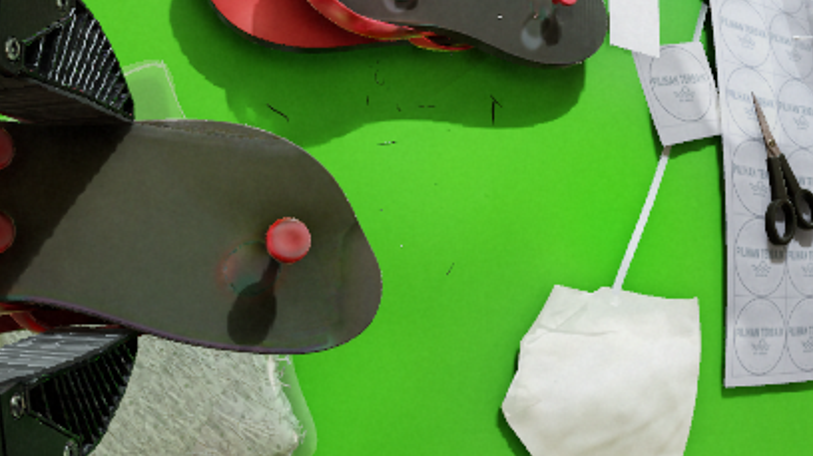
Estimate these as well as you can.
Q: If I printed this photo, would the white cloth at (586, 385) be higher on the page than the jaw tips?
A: no
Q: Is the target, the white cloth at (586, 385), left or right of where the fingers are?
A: right
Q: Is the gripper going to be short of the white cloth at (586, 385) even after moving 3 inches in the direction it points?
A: yes
